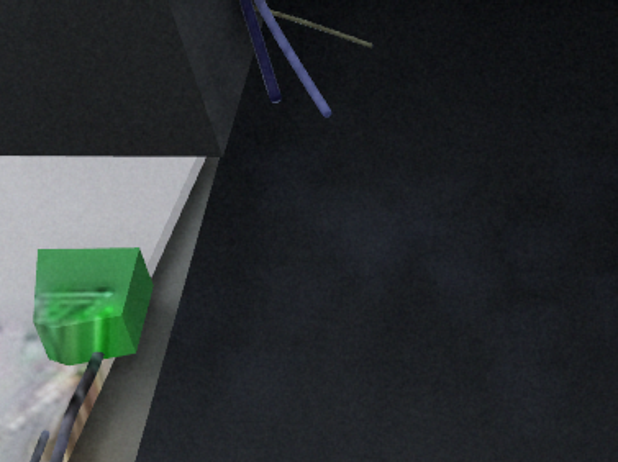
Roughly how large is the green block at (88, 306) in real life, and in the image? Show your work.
Physical size ≈ 7.6 cm
Edges: (34, 306), (148, 306)
Size in pixels = 148 − 34 = 114 px
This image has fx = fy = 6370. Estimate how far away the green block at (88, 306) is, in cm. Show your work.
Distance = focal length × physical size ÷ size in pixels = 6370 × 7.6 ÷ 114 = 424.7 cm
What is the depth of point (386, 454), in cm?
378.2
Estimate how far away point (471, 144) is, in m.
3.924
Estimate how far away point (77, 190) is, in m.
4.178
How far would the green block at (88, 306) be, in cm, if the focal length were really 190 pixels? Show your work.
Distance = focal length × physical size ÷ size in pixels = 190 × 7.6 ÷ 114 = 12.7 cm
